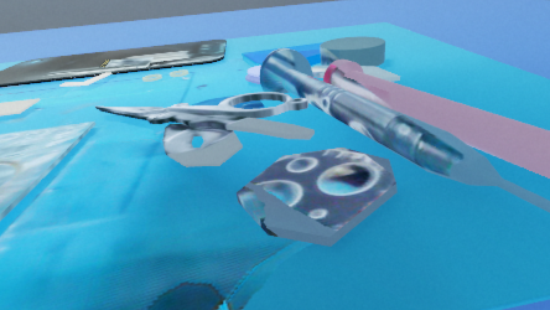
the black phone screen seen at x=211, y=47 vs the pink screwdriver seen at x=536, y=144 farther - the black phone screen
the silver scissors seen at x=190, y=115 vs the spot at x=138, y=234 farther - the silver scissors seen at x=190, y=115
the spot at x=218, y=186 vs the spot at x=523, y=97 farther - the spot at x=523, y=97
